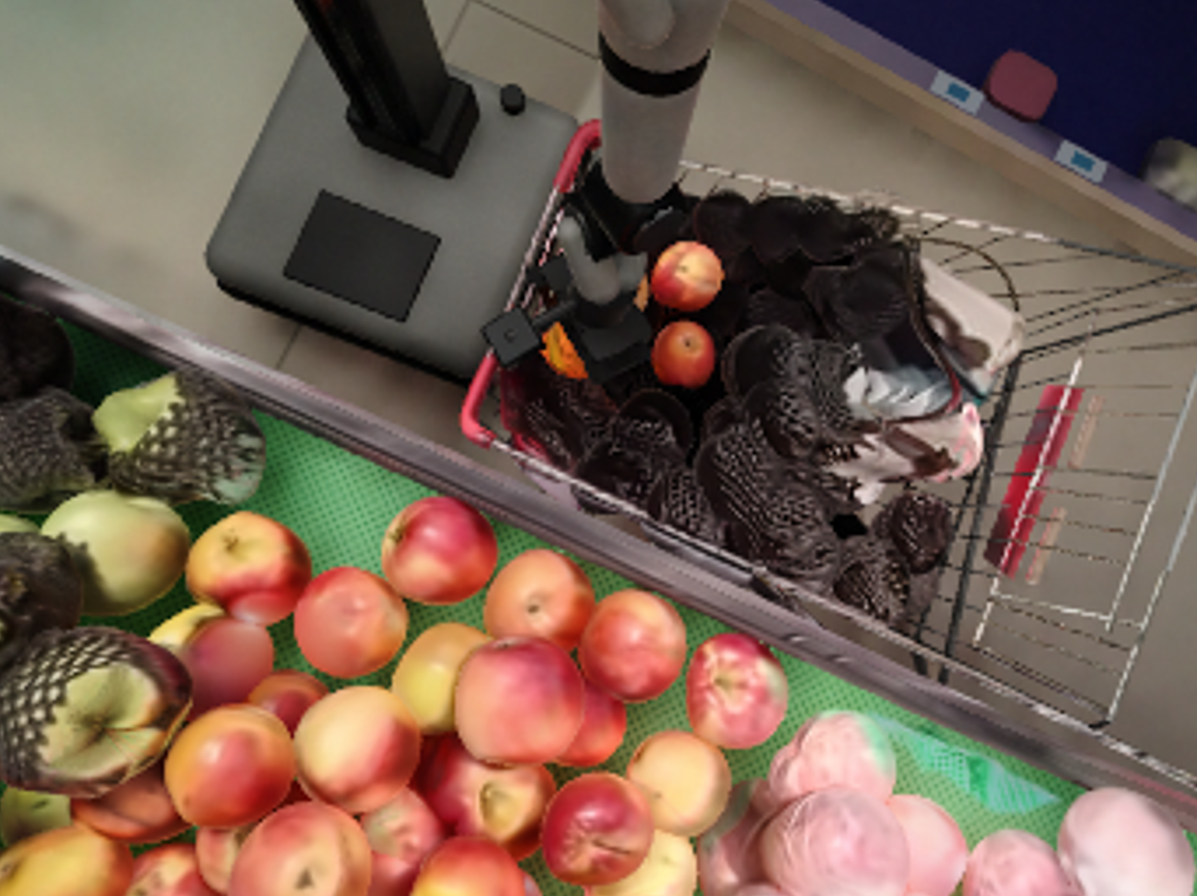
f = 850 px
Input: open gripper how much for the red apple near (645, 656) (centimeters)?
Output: Approximately 7.1 centimeters.
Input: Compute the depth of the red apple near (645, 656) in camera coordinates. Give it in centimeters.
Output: Approximately 57.5 centimeters.
